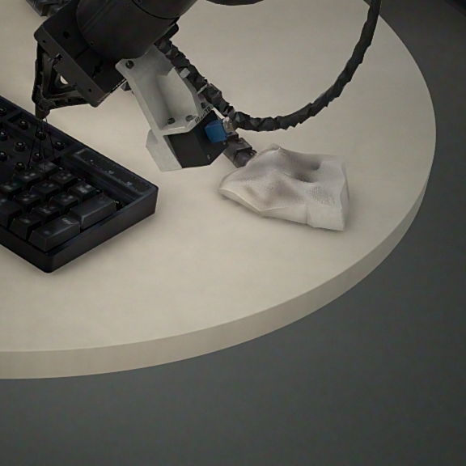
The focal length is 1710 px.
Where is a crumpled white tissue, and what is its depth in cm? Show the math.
Position in the image: (324, 192)
Endpoints: (228, 173), (349, 195)
Apparent size = √((349 - 228)² + (195 - 173)²) = 123 px
Actual size ≈ 9.6 cm
Distance from the camera = focal length · actual size / apparent size = 1710 · 9.6 / 123 = 133.5 cm
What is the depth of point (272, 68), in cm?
151.1
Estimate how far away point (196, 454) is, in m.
2.18
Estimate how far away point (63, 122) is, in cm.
139.2
